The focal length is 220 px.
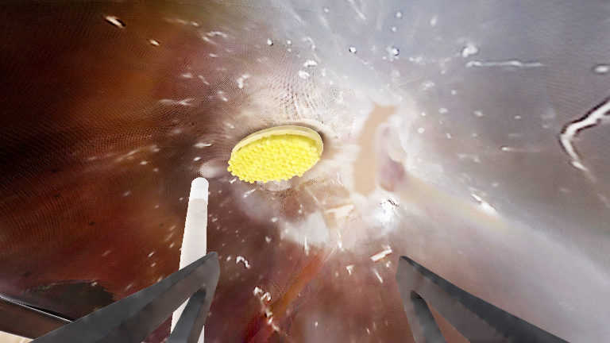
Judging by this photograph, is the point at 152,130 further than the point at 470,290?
Yes

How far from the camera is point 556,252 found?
154mm

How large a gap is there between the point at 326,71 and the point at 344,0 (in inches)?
3.21

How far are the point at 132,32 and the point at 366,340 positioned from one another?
0.41 metres

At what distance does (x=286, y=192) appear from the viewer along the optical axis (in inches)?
13.71

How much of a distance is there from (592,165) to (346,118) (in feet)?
0.60

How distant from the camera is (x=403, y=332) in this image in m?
0.27

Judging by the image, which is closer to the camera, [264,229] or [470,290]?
[470,290]

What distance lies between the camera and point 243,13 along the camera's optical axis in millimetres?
158

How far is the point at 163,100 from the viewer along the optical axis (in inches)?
8.84

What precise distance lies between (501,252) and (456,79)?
0.16m

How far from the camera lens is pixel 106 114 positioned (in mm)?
202

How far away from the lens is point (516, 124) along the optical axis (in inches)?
5.36

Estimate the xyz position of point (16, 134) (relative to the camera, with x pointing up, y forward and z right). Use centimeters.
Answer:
(2.8, 16.4, -21.9)

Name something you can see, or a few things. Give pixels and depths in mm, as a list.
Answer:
- yellow scrub brush (280,143): 252 mm

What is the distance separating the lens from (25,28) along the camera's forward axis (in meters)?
0.12

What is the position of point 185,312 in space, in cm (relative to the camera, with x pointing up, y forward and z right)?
(-5.8, 8.9, -4.9)

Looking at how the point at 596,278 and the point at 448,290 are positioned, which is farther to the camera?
the point at 596,278
